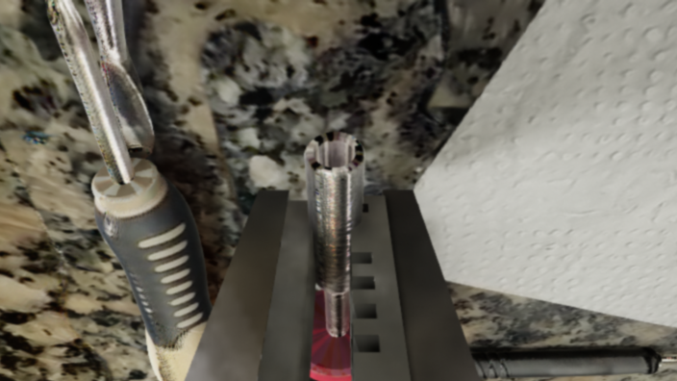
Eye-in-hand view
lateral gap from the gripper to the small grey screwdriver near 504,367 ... Right 3.7 centimetres
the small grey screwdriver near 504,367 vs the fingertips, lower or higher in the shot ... Lower
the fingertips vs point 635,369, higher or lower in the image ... Higher
